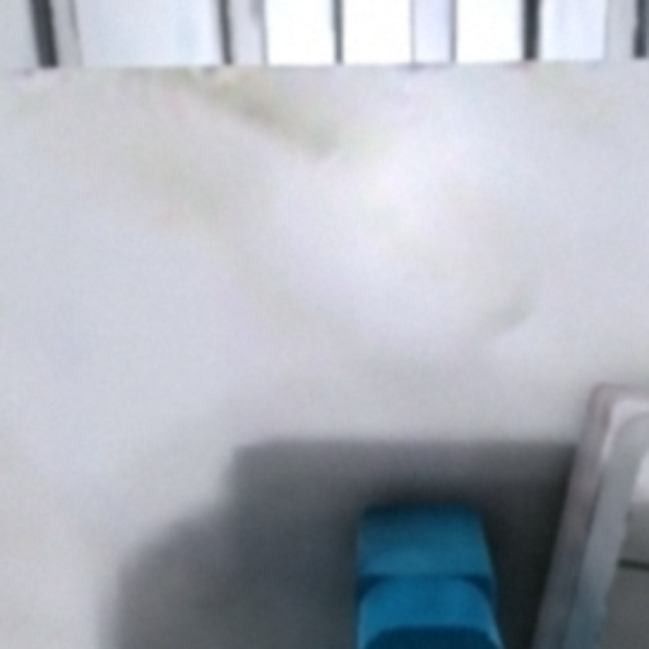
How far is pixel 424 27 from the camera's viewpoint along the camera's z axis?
0.611 ft

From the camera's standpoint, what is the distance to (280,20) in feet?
0.582

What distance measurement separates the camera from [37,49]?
18.5cm

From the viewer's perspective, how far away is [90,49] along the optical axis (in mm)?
183

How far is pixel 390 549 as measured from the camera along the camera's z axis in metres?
0.160

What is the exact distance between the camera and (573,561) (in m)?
0.165

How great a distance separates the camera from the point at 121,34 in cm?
18.2
